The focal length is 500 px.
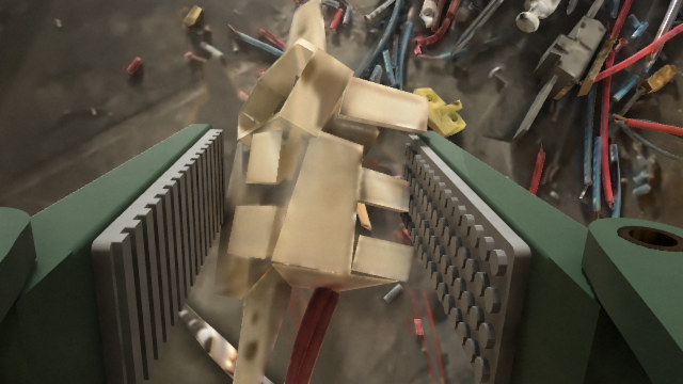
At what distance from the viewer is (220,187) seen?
114 millimetres

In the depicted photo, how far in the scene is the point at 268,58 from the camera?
0.284 m

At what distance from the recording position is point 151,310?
0.066 metres

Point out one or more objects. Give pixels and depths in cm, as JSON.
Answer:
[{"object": "blue wire", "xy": [587, 178], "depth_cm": 26.1}, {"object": "cream plastic block", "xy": [303, 104], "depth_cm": 9.8}, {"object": "red wire", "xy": [603, 159], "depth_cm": 26.3}]

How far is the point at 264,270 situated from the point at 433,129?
0.623ft

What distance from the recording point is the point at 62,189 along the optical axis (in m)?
0.270

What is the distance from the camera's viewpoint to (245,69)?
0.927 feet

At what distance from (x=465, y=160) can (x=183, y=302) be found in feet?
0.184

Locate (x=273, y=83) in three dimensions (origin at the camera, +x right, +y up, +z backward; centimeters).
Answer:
(-1.7, 2.7, -12.2)

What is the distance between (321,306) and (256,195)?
2.9 cm

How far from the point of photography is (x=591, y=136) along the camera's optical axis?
0.873 feet

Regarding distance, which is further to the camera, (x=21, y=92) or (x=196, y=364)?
(x=21, y=92)

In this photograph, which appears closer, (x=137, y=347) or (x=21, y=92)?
(x=137, y=347)

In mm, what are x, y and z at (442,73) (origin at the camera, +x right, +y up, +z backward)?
(57, 67, -280)

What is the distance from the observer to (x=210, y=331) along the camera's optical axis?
0.811ft

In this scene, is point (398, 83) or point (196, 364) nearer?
point (196, 364)

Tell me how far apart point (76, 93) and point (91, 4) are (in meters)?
0.056

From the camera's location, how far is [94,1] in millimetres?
294
